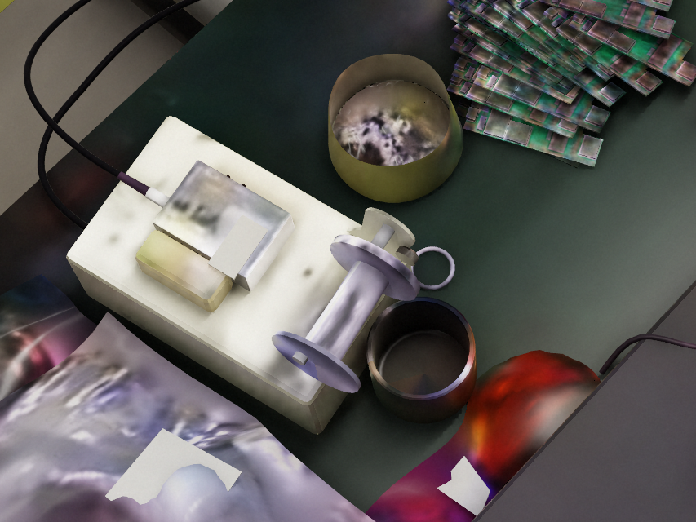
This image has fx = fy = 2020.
Input: Please determine how far apart the yellow container at x=438, y=165 and the dark round pot at x=435, y=373 are. [mm]
Output: about 124 mm
Input: How far is the surface at x=227, y=344 from the surface at x=131, y=396? [mm]
Output: about 62 mm
Input: Less than 2900 mm from the camera: is that where the dark round pot at x=435, y=373 is? Reply YES or NO.
Output: YES
Input: distance camera the white box at x=182, y=203
[mm]
Output: about 1136 mm
Input: dist the stacked board at x=485, y=31 to the surface at x=243, y=121? [mm]
Output: about 160 mm
Input: Any idea how far the surface at x=31, y=243 is from the surface at x=77, y=516? [mm]
Output: about 231 mm
